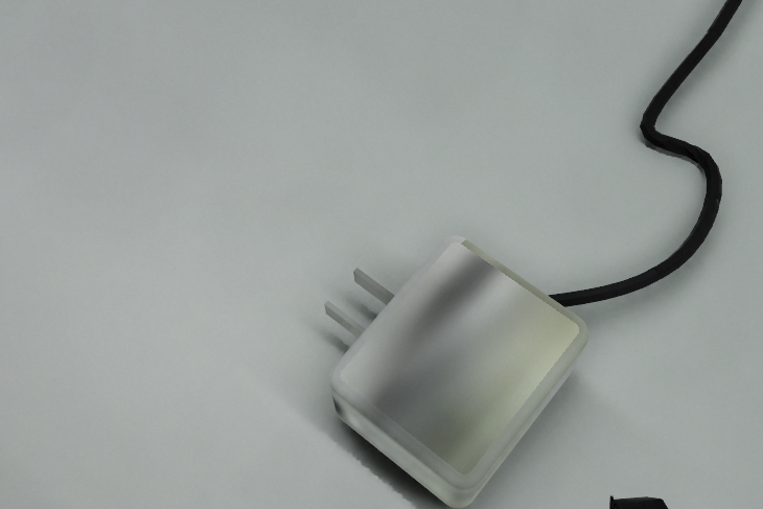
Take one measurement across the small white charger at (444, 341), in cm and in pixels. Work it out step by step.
Real size ≈ 5.7 cm
Edges: (368, 441), (504, 265)
Size in the image = √((504 - 368)² + (441 - 265)²) = 222 px
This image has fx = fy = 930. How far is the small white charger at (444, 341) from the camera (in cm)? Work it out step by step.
Depth = focal length · real size / size in the image = 930 · 5.7 / 222 = 23.9 cm
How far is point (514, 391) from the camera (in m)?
0.227
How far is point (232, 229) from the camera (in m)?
0.286
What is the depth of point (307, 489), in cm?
25.2
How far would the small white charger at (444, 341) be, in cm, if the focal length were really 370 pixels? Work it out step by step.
Depth = focal length · real size / size in the image = 370 · 5.7 / 222 = 9.5 cm
